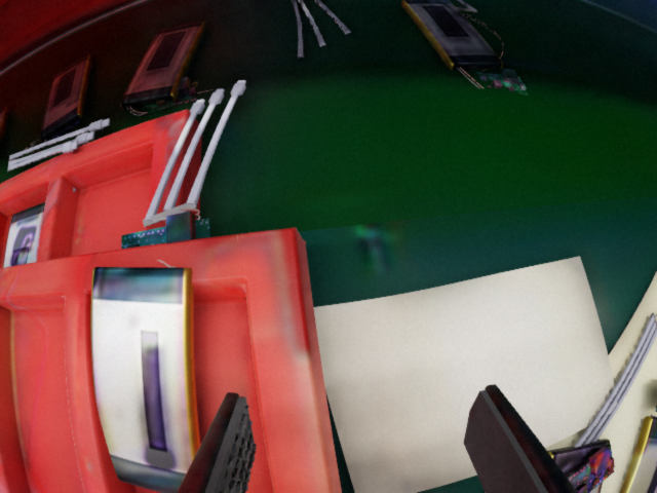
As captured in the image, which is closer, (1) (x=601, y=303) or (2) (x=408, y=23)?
(1) (x=601, y=303)

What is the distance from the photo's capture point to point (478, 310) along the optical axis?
17.5cm

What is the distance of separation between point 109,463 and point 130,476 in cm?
1.3

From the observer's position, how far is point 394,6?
0.900 ft

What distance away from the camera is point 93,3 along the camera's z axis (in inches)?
11.84

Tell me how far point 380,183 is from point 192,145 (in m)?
0.119

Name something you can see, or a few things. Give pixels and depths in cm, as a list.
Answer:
- battery pack [130, 386]: 12.1 cm

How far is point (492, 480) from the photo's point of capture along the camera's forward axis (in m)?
0.068

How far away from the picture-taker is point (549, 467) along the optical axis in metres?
0.052

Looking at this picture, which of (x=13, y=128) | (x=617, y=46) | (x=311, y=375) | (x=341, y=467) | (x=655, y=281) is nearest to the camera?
(x=311, y=375)

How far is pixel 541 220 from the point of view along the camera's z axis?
195 mm

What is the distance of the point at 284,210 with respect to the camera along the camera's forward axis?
0.658 feet

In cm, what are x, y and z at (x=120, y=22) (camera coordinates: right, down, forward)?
(-27.2, -29.4, 29.7)

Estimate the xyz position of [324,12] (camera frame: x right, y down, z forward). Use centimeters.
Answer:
(-0.4, -23.3, 27.0)

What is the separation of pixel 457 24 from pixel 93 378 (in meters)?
0.389

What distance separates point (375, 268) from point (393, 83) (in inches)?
5.94

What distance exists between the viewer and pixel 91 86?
25.5 cm

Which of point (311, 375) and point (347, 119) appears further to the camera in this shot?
point (347, 119)
